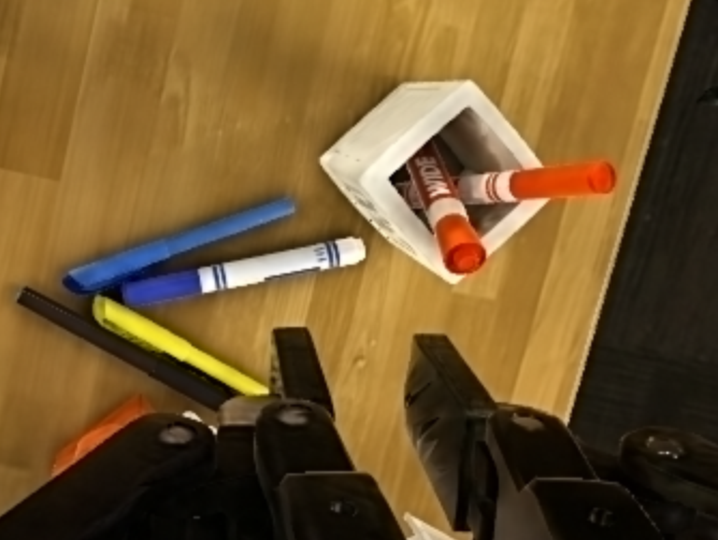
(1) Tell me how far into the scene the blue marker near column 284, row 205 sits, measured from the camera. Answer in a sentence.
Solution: The range from the camera to the blue marker near column 284, row 205 is 439 millimetres.
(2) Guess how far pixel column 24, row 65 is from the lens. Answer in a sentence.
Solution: The depth of pixel column 24, row 65 is 396 millimetres.
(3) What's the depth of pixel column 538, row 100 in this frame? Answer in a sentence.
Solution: The depth at pixel column 538, row 100 is 473 millimetres.
